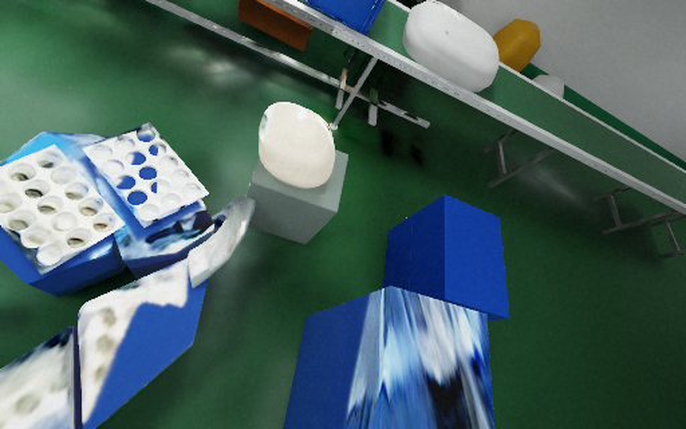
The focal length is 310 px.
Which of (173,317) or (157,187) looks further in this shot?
(157,187)

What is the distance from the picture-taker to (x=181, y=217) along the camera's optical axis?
53.99 inches

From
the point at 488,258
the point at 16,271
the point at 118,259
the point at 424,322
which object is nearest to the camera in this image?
the point at 424,322

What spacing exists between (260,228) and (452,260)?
42.88 inches

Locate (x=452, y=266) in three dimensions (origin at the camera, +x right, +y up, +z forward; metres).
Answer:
(0.554, -0.262, 1.567)

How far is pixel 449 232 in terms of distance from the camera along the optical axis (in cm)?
165.1

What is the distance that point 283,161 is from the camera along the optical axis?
4.268 ft

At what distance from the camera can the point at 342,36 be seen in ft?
5.827

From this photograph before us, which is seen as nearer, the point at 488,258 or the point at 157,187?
the point at 157,187

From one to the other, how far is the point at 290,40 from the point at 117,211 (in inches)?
75.20

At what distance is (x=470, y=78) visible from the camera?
6.388ft

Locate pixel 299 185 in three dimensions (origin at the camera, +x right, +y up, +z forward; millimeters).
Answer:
(-197, 130, 1399)

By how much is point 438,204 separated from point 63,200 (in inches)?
68.68

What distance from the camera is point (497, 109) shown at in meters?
2.103

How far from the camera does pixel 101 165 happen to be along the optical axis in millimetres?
1323

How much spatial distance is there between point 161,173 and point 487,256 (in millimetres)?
1692

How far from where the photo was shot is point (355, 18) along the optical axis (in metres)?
1.733
